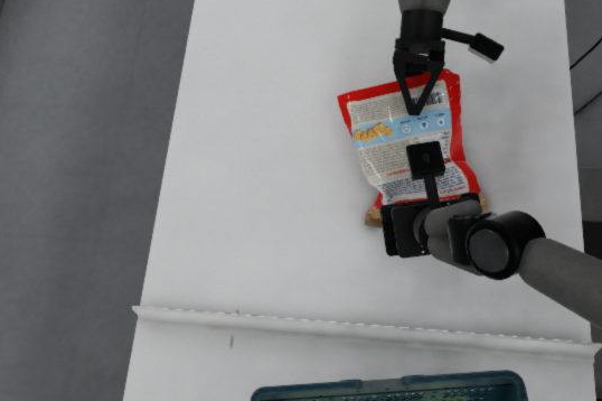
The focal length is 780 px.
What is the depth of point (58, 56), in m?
2.31
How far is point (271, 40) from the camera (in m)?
1.30
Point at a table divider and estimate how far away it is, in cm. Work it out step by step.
Pixel: (280, 324)
Edges: (136, 313), (596, 352)
Apparent size = √((596 - 136)² + (352 - 313)²) = 462 px
Actual size ≈ 59.5 cm
Depth = focal length · actual size / apparent size = 780 · 59.5 / 462 = 100.5 cm
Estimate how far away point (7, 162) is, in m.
2.17
